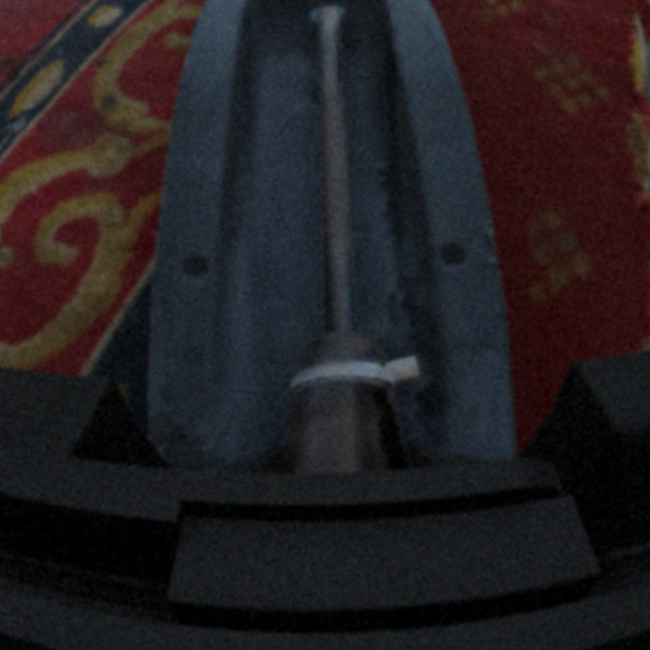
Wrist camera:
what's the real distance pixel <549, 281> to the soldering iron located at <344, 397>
196 millimetres

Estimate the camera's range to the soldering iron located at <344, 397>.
150 millimetres

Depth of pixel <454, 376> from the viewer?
183 millimetres

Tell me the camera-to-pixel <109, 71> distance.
373 millimetres

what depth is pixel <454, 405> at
179 millimetres

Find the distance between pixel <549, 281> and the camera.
296 millimetres

